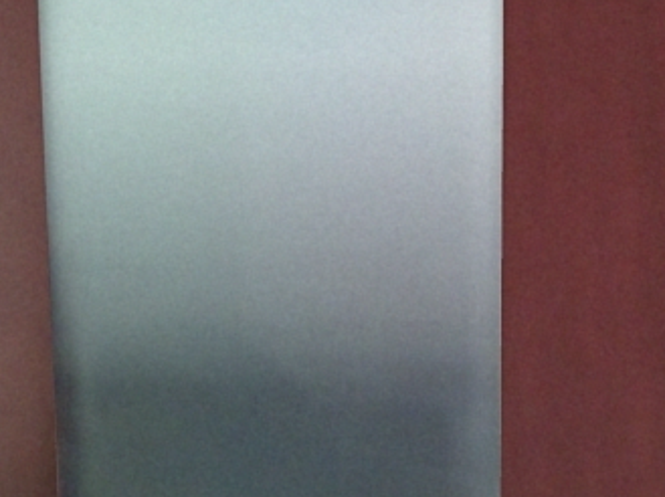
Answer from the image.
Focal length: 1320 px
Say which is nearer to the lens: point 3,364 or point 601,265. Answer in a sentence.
It looks like point 3,364 is nearer.
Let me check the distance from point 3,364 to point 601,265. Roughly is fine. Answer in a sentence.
I get 10 centimeters.
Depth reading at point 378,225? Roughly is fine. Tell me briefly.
Looks like 7 centimeters.
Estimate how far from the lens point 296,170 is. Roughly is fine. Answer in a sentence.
Point 296,170 sits about 7 centimeters away.
